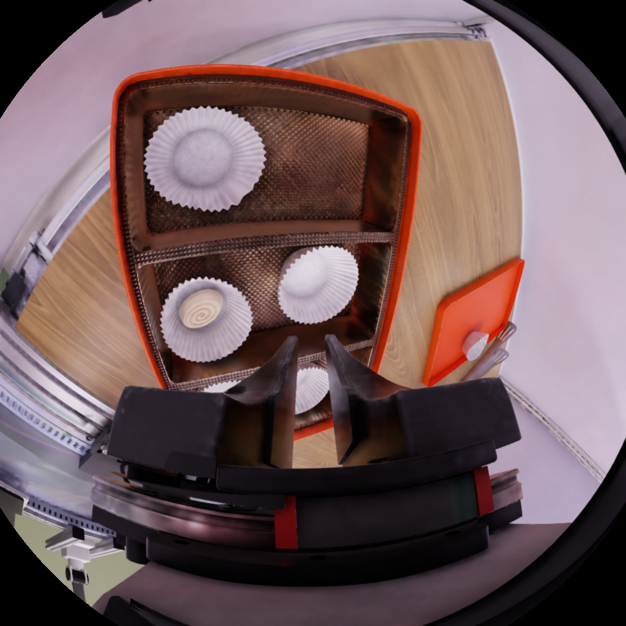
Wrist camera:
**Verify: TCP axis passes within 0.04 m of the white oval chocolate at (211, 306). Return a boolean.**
false

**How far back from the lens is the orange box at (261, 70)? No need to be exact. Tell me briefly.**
About 0.09 m from the camera.

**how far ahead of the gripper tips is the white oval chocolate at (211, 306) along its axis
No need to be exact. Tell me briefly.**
Estimated 0.04 m.

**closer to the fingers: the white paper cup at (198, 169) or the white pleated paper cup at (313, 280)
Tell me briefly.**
the white pleated paper cup

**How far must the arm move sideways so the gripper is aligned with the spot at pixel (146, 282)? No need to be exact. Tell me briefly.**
0.11 m left, more or less.

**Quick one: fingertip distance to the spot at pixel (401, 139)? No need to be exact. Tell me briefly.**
The spot at pixel (401, 139) is 0.16 m away.

